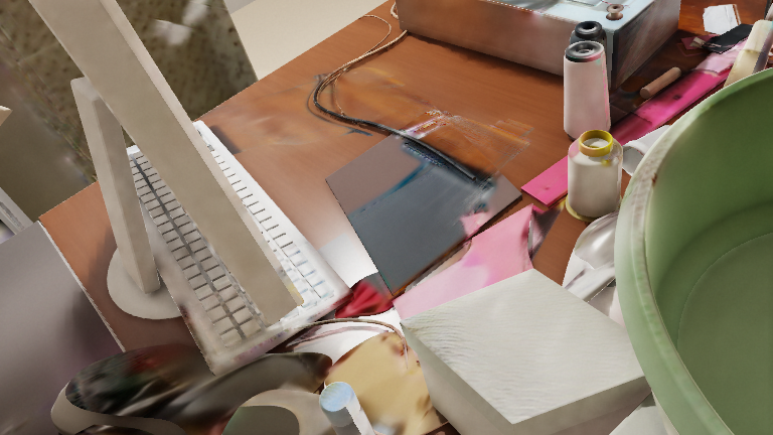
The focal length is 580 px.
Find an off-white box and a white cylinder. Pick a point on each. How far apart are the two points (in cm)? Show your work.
Off-white box: at (510, 347), depth ~ 37.4 cm
White cylinder: at (336, 407), depth ~ 40.4 cm
Gap across the image ~ 12.4 cm
Depth gap = 40.4 - 37.4 = 3.0 cm
Total distance = sqrt(gap across the image**2 + depth gap**2) = sqrt(12.4**2 + 3.0**2) = 12.8 cm
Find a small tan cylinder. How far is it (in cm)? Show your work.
Pixel: (648, 89)
Opposite edges: (641, 96), (680, 69)
Size in pixels = sqrt((680 - 641)**2 + (96 - 69)**2) = 47 px
True size ~ 6.2 cm
Distance from the camera = focal length * true size / size in pixels = 580 * 6.2 / 47 = 76.5 cm
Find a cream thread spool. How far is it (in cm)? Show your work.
Pixel: (595, 165)
Opposite edges: (567, 175), (621, 176)
Size in pixels = sqrt((621 - 567)**2 + (176 - 175)**2) = 54 px
True size ~ 5.1 cm
Distance from the camera = focal length * true size / size in pixels = 580 * 5.1 / 54 = 54.8 cm
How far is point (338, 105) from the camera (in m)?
0.867
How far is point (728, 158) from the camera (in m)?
0.359
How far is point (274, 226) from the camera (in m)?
0.686
